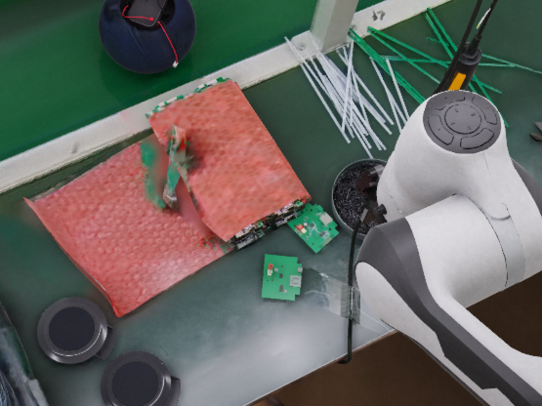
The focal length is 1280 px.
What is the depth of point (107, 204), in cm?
170.4
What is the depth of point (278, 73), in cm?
181.6
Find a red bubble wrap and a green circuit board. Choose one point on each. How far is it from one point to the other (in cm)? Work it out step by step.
Red bubble wrap: at (216, 189), depth ≈ 168.7 cm
Green circuit board: at (278, 273), depth ≈ 169.4 cm
Gap across the image ≈ 13.8 cm
Depth gap = 169.4 − 168.7 = 0.7 cm
Straight-line distance = √(gap across the image² + depth gap²) = √(13.8² + 0.7²) = 13.8 cm
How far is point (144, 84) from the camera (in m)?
1.792
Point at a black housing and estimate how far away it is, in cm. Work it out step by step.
Pixel: (90, 334)
Opposite edges: (37, 330), (116, 330)
Size in the image = 116 − 37 = 79 px
Physical size ≈ 10.1 cm
Distance from the camera = focal length × physical size / size in the image = 1280 × 10.1 / 79 = 163.6 cm
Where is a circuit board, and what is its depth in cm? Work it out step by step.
Pixel: (321, 224)
Opposite edges: (302, 213), (328, 241)
Size in the image = √((328 − 302)² + (241 − 213)²) = 38 px
Physical size ≈ 5.2 cm
Distance from the camera = focal length × physical size / size in the image = 1280 × 5.2 / 38 = 175.2 cm
